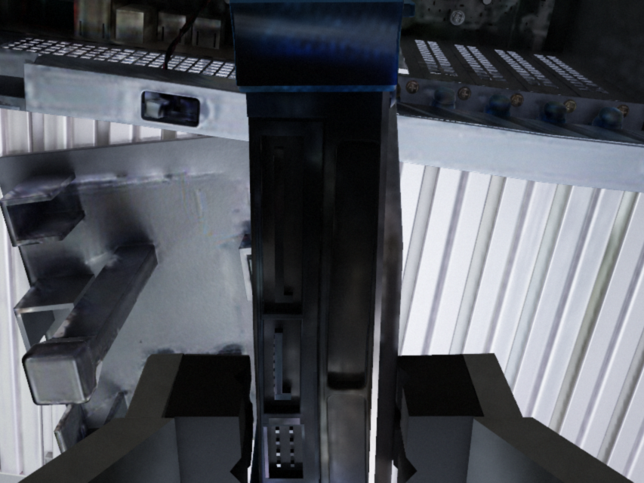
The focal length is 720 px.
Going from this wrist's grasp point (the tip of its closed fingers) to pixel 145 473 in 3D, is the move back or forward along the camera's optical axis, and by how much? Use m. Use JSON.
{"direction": "back", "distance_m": 0.025}

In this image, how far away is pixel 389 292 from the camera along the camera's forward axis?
9.6cm

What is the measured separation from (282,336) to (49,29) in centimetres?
32.8

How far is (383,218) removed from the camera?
88 millimetres

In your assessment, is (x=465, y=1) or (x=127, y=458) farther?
(x=465, y=1)

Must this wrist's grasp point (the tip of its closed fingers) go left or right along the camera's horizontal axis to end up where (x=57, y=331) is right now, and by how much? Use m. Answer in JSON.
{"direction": "left", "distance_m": 0.133}

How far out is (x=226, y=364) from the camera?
4.01 inches

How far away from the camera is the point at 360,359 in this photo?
0.319 ft

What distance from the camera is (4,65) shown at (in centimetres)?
24.9

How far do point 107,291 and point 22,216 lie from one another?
0.251 ft

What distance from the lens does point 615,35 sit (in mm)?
323

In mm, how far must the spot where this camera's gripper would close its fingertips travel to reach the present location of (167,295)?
373

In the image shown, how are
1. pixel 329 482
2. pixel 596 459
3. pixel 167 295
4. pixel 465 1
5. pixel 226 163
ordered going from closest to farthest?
pixel 596 459 < pixel 329 482 < pixel 465 1 < pixel 226 163 < pixel 167 295

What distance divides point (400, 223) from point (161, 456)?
43 mm

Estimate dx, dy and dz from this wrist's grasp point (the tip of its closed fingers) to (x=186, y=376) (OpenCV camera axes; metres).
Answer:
(-0.019, -0.004, -0.013)

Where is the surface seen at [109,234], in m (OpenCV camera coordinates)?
(-0.134, -0.005, 0.455)

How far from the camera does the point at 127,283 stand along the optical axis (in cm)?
40.7

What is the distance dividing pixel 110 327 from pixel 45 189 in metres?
0.099

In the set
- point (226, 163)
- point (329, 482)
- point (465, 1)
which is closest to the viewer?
point (329, 482)

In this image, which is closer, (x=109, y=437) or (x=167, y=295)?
(x=109, y=437)

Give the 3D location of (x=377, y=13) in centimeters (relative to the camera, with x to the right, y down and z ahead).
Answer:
(0.5, -2.2, 7.0)

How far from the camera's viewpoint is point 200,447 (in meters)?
0.093

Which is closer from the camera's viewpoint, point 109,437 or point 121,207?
point 109,437

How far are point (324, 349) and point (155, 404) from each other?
0.023 m

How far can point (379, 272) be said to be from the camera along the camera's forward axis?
0.090 metres

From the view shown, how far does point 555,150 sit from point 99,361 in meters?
0.236

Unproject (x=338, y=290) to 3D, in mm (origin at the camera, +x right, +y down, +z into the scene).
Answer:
(2, 6, 93)
